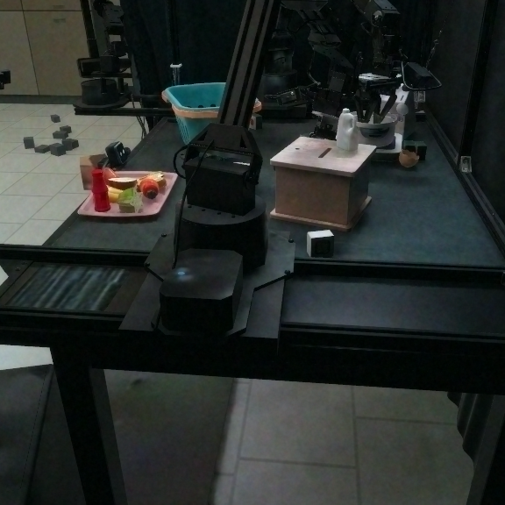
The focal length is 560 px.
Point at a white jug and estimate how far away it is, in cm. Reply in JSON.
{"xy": [349, 133], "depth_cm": 96.4}
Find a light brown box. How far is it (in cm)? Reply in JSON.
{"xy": [337, 197], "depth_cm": 93.1}
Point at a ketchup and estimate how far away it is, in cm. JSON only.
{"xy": [103, 195], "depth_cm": 100.7}
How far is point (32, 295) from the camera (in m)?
0.783
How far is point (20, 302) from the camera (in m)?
0.769
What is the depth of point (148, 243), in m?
0.918
